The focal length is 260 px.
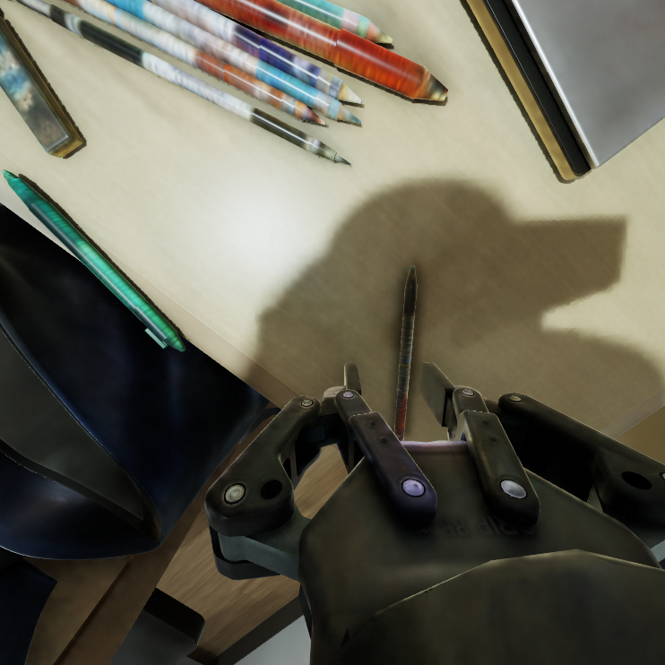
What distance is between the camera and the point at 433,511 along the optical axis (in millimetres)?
64

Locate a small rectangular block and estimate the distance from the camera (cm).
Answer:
(35, 90), 14.5 cm

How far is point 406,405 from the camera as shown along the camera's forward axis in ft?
0.649

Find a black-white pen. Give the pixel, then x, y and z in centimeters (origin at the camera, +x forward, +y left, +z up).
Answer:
[72, 22], at (13.7, 13.3, 15.9)

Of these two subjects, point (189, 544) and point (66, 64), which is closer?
point (66, 64)

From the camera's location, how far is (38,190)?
0.556ft

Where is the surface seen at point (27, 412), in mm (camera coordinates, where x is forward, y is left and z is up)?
(179, 201, -53)

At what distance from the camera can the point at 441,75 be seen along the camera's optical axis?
14.2cm

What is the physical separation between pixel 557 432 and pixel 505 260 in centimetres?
11.4

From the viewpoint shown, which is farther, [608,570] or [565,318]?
[565,318]

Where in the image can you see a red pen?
(307,37)

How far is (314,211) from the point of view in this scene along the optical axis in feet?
0.543

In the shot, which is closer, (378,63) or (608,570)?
(608,570)

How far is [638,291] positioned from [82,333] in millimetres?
368

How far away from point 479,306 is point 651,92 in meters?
0.123

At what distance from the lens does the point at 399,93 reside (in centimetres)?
14.5

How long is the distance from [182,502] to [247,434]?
0.265 m

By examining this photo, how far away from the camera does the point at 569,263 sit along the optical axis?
16.8 cm

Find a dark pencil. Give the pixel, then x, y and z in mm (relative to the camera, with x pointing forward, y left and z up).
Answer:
(410, 282), at (169, -51, 32)

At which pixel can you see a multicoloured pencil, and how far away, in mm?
[222,73], 141 mm

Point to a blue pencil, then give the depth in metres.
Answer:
[155, 19], 0.135 metres

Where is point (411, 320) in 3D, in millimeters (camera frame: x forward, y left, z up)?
(176, -54, 8)

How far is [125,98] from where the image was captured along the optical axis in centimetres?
15.2
